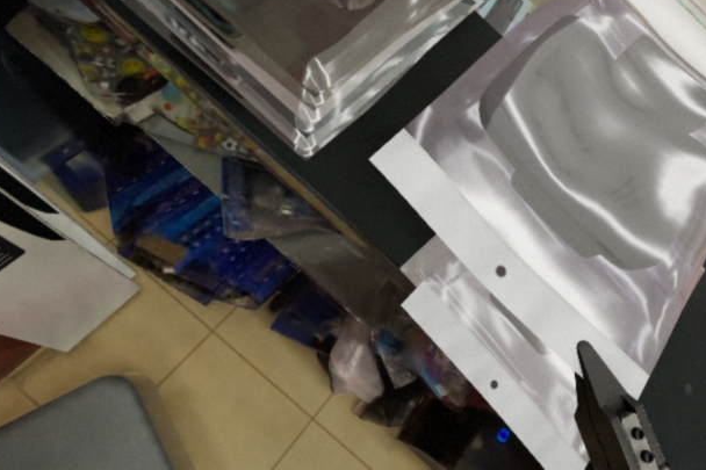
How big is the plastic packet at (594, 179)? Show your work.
Real size ~ 17.3 cm
Edges: (471, 65), (698, 274)
Size in pixels = sqrt((698 - 471)**2 + (274 - 65)**2) = 309 px
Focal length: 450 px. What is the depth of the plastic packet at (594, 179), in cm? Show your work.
Depth = focal length * real size / size in pixels = 450 * 17.3 / 309 = 25.2 cm
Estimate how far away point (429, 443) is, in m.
1.097
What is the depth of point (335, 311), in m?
1.236
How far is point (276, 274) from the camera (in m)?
1.211
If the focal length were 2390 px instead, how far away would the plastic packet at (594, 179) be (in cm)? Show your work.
Depth = focal length * real size / size in pixels = 2390 * 17.3 / 309 = 133.8 cm
